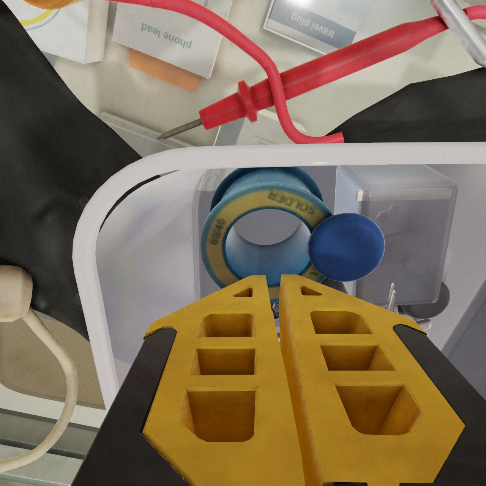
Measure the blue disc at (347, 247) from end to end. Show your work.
True span: about 2.0 cm
Edges: (308, 247), (384, 247)
Span in the image = 384 - 308 = 76 px
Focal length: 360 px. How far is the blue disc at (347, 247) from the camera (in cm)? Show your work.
Depth = focal length * true span / span in the image = 360 * 2.0 / 76 = 9.5 cm
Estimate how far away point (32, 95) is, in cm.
10.7
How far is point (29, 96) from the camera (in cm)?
10.7
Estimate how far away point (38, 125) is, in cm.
11.2
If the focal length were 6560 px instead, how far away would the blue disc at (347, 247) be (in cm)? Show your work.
Depth = focal length * true span / span in the image = 6560 * 2.0 / 76 = 172.6 cm
